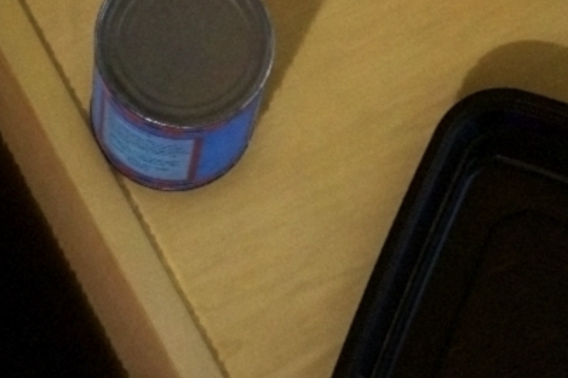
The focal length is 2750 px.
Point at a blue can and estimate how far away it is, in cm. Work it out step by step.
Location: (201, 46)
Endpoints: (92, 68), (266, 78)
Size in the image = √((266 - 92)² + (78 - 68)²) = 174 px
True size ≈ 7.2 cm
Distance from the camera = focal length · true size / size in the image = 2750 · 7.2 / 174 = 113.8 cm
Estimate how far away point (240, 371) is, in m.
1.222
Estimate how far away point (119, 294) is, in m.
1.277
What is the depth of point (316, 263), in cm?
123.8
